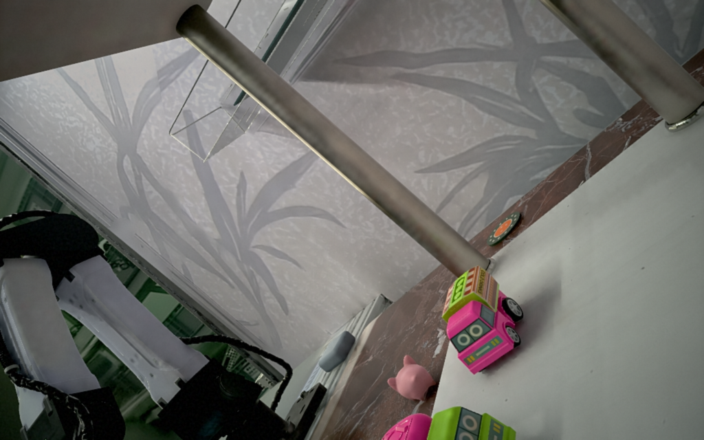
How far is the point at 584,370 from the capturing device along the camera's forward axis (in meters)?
0.207

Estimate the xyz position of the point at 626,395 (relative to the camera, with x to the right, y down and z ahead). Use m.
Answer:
(0.091, 0.058, 0.179)

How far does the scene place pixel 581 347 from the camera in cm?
22.0

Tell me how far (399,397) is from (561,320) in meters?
0.312

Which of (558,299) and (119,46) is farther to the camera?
(119,46)

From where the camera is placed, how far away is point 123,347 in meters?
0.645

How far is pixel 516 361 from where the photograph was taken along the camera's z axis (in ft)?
0.832

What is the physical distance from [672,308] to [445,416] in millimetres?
90

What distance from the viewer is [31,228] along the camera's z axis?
62.0 cm

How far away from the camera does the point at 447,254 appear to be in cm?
36.5

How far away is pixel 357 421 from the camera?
1.885ft

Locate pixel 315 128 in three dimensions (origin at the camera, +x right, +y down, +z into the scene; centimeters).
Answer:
(-2.4, -6.0, 35.7)

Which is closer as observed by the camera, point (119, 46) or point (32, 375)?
point (119, 46)

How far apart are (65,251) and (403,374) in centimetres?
41.8

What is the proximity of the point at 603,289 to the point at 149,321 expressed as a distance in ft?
1.867

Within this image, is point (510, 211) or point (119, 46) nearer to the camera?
point (119, 46)

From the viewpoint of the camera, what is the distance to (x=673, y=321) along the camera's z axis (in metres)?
0.187
